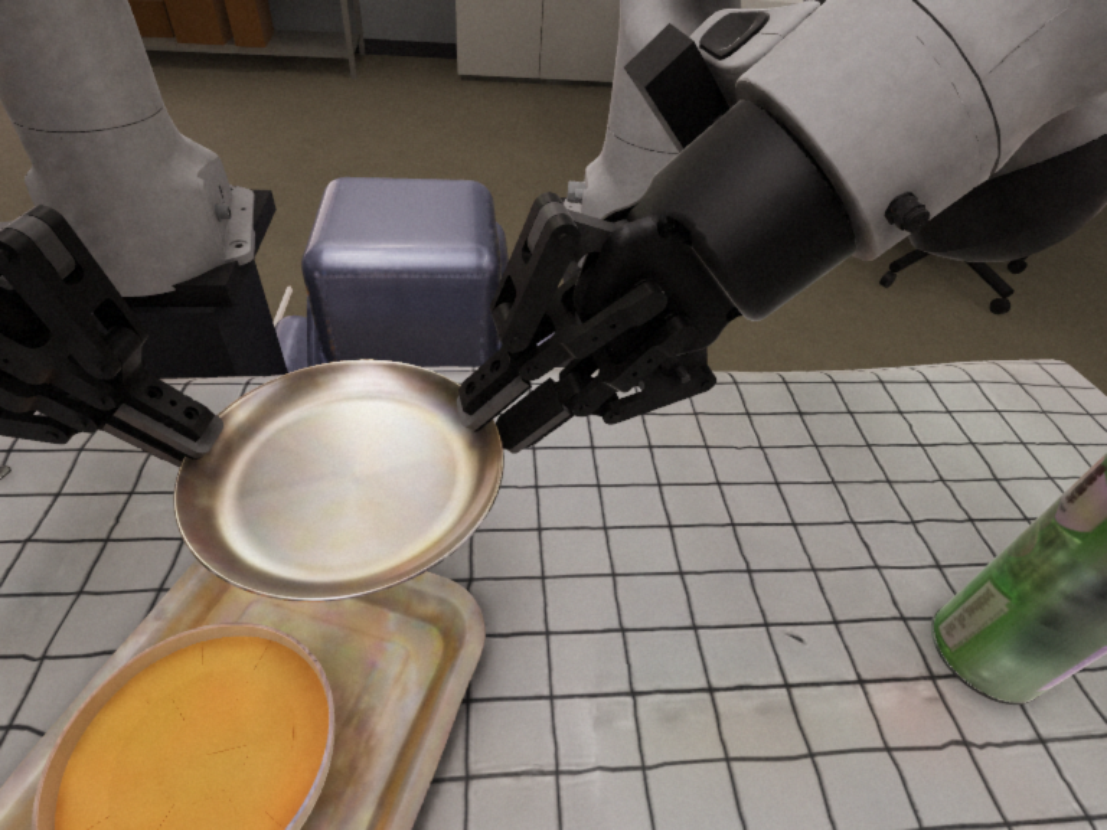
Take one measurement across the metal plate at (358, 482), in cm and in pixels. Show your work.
Physical size ≈ 14.0 cm
Edge pixels: (174, 513), (502, 448)
Size in the image = √((502 − 174)² + (513 − 448)²) = 334 px
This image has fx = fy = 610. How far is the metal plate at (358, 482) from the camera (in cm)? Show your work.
Depth = focal length × physical size ÷ size in the image = 610 × 14.0 ÷ 334 = 25.6 cm
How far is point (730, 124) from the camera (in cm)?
22.3
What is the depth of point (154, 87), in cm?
50.8
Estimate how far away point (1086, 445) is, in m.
0.54
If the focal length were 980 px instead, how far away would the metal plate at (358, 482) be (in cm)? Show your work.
Depth = focal length × physical size ÷ size in the image = 980 × 14.0 ÷ 334 = 41.1 cm
